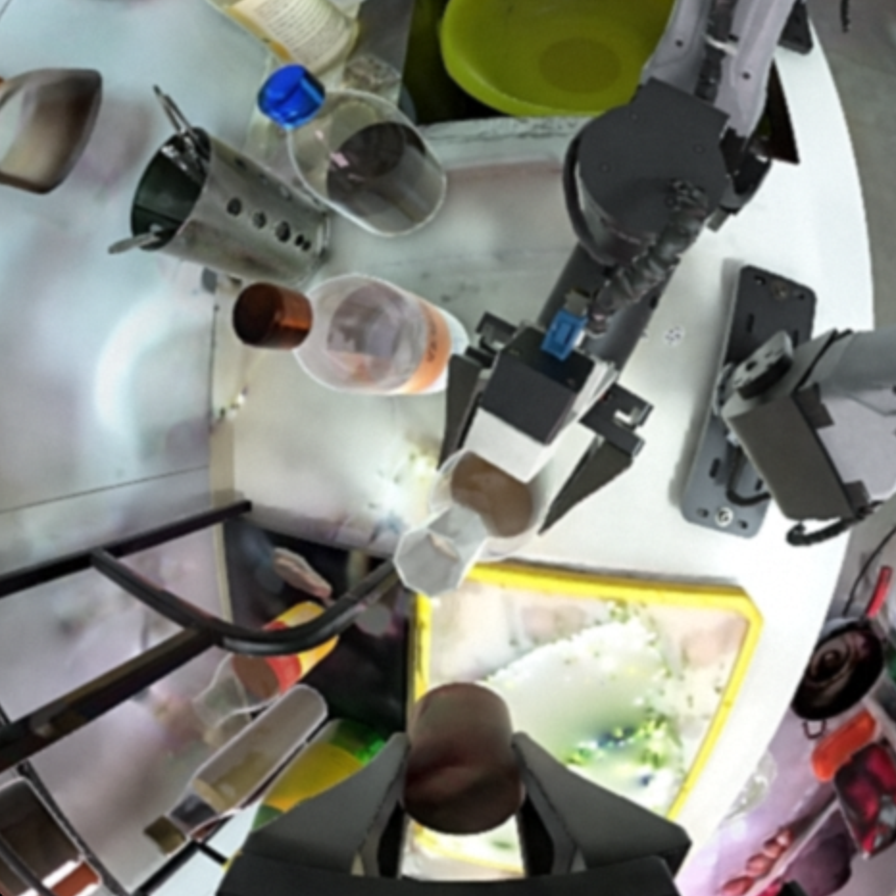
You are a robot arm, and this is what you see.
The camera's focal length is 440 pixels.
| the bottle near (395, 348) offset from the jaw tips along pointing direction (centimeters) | 11.0 |
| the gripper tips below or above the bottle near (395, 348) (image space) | below |
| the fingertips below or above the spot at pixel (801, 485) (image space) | below |
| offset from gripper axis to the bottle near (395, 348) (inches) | left: 1.3, up: 5.5 |
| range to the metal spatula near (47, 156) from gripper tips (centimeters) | 38.9 |
